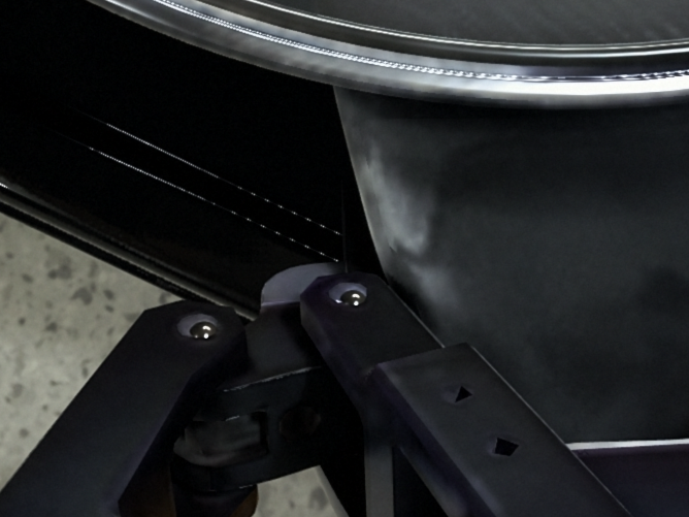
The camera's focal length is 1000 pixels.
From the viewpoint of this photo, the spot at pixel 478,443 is 0.091 m away.
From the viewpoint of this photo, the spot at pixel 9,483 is 0.095 m away.
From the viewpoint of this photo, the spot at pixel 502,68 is 0.121 m away.
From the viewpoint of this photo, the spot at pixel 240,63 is 0.209 m away.
